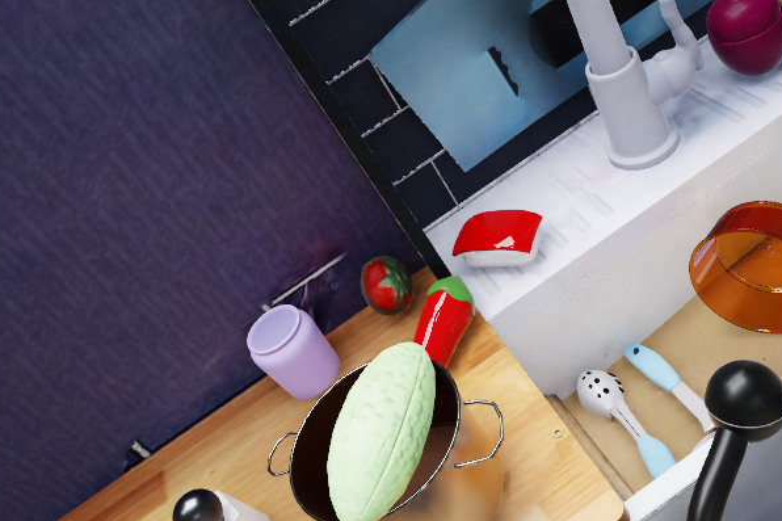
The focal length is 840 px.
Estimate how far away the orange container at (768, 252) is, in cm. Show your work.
Actual size ~ 8.9 cm
Opposite edges: (755, 331), (764, 200)
Size in the image = sqrt((764 - 755)**2 + (331 - 200)**2) = 131 px
Distance = focal length * actual size / size in the image = 840 * 8.9 / 131 = 57.1 cm
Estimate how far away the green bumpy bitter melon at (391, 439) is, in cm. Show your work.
Actual size ~ 4.2 cm
Opposite edges: (337, 421), (422, 450)
Size in the image = sqrt((422 - 337)**2 + (450 - 421)**2) = 90 px
Distance = focal length * actual size / size in the image = 840 * 4.2 / 90 = 39.2 cm
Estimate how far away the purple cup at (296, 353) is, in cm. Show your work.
Actual size ~ 6.6 cm
Opposite edges: (259, 317), (328, 385)
Size in the image = sqrt((328 - 259)**2 + (385 - 317)**2) = 97 px
Distance = focal length * actual size / size in the image = 840 * 6.6 / 97 = 57.2 cm
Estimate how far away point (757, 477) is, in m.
0.443
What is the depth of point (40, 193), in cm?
48.7
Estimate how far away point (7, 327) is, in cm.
51.6
